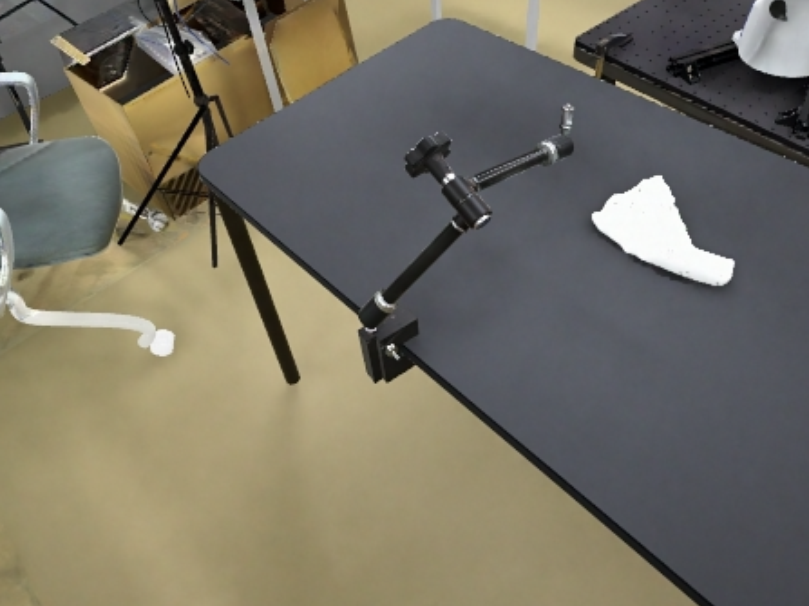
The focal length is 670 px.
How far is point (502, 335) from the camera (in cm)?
91.3
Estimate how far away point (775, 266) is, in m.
0.949
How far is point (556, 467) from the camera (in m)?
0.780
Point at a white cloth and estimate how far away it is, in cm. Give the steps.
Position in the image: (666, 246)
Opposite edges: (622, 193), (694, 280)
Apparent span = sqrt((694 - 622)**2 + (280 - 193)**2) = 113 px
True span ~ 17.0 cm
Distance from the camera = focal length * true span / apparent span = 670 * 17.0 / 113 = 100.8 cm
